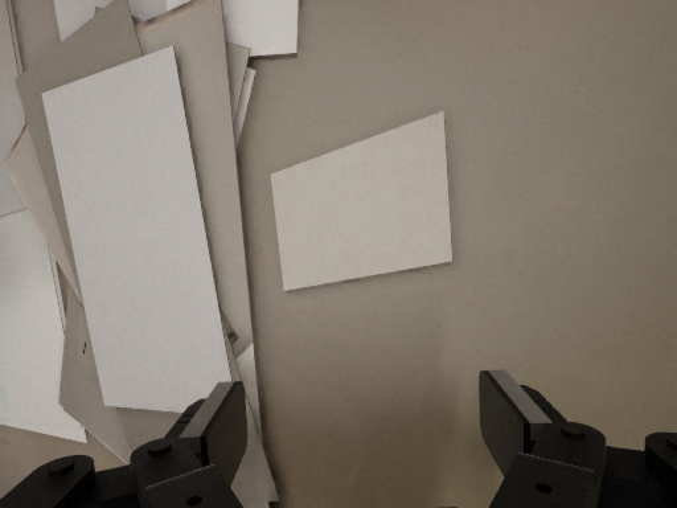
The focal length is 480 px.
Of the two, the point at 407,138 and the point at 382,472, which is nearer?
the point at 407,138

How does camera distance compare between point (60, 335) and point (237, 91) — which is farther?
point (60, 335)

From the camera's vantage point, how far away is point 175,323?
312 millimetres

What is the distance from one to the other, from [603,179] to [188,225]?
22.3 centimetres

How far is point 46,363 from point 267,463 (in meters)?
0.24

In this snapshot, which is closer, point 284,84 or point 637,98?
point 637,98

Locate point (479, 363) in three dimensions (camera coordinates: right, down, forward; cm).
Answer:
(6.7, 5.2, 22.9)

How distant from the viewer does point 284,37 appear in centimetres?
25.7

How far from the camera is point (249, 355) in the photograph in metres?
0.29

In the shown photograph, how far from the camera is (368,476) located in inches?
10.56

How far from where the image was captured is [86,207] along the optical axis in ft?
1.10

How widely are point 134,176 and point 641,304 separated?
0.943 feet

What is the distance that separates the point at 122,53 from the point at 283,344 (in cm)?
20.8

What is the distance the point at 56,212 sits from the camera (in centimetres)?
35.2

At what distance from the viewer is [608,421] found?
0.20 metres

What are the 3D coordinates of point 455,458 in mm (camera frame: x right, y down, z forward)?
(59, 102, 241)

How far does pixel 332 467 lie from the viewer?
0.918ft
